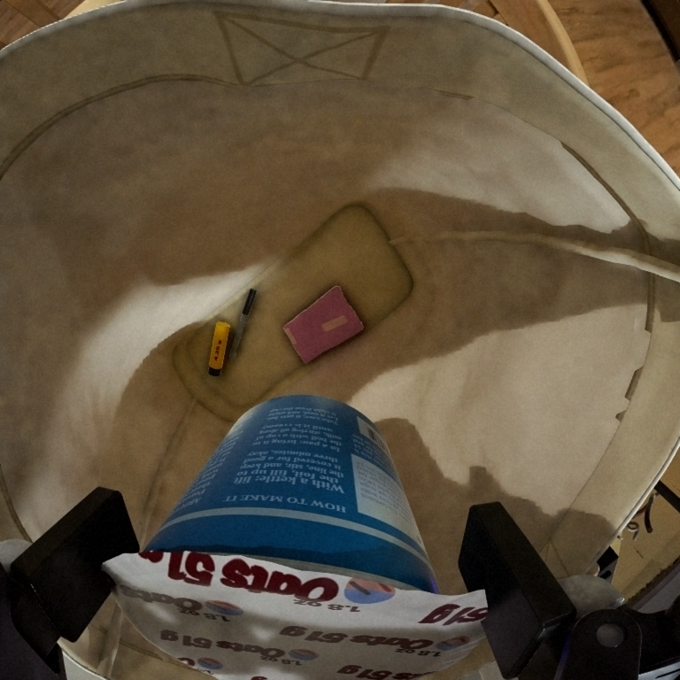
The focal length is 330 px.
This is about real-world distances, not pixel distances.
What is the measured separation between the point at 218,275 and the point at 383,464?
0.238 metres

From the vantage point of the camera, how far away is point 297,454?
0.082 m

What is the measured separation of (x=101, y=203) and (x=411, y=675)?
0.186 m

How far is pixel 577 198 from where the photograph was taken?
0.077 meters

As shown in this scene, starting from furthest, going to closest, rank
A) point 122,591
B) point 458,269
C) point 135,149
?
point 458,269 → point 135,149 → point 122,591

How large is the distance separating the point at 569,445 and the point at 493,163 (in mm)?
109

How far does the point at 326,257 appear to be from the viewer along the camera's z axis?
14.16 inches

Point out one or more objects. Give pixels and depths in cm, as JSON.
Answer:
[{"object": "pink rectangular packet", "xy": [338, 322], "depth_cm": 37.1}]

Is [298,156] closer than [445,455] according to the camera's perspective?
Yes

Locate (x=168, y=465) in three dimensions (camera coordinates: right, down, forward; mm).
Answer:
(-148, 108, 248)

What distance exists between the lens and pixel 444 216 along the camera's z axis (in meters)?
0.200

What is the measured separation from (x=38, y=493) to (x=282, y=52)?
0.163 m

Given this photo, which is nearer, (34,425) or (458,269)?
(34,425)

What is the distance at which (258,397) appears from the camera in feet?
1.327

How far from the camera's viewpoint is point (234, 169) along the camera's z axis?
5.41 inches

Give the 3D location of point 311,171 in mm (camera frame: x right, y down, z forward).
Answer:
(-16, -97, 174)

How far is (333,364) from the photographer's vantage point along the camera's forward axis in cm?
37.3

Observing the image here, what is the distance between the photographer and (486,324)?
17.3cm
